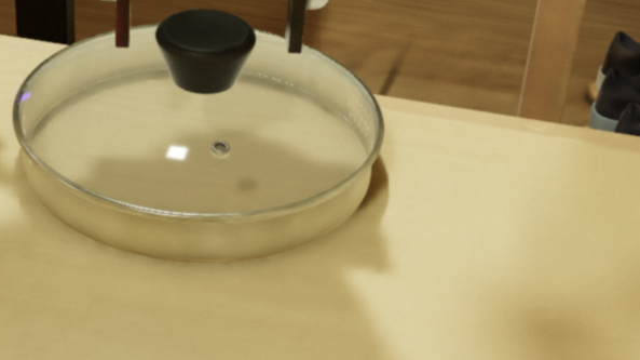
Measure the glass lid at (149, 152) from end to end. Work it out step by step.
Actual size ≈ 20.1 cm
Edges: (28, 183), (374, 96)
Size in pixels = sqrt((374 - 28)^2 + (183 - 96)^2) = 357 px
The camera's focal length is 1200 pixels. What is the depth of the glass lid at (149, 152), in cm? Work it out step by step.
Depth = focal length * actual size / size in pixels = 1200 * 20.1 / 357 = 67.6 cm
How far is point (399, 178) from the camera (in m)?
0.687
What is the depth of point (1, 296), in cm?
57.3
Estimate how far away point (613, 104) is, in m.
2.207
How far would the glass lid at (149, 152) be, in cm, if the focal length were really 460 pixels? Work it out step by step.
Depth = focal length * actual size / size in pixels = 460 * 20.1 / 357 = 25.9 cm
